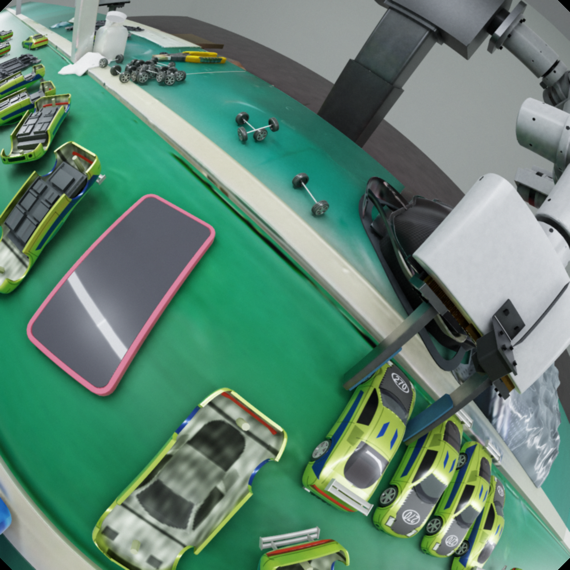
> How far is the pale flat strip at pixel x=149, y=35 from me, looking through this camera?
47.3 cm
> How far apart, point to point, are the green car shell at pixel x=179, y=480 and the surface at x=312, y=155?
41.4 cm
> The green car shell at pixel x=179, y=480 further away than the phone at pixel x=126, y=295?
no
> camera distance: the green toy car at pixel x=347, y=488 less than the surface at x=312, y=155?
yes
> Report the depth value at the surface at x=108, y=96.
28.8 cm
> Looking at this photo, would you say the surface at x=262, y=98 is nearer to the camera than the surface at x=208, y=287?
no
